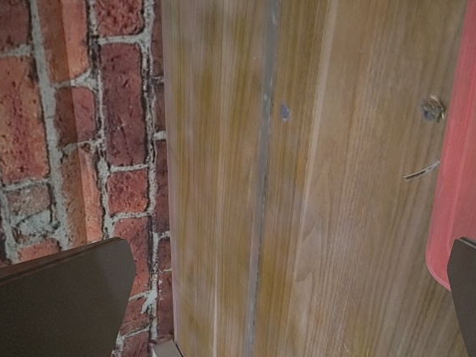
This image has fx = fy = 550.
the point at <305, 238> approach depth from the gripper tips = 0.266m
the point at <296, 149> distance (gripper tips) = 0.379m
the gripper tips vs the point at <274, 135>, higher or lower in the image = lower
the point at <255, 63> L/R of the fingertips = left
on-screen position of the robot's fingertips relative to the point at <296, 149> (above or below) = below
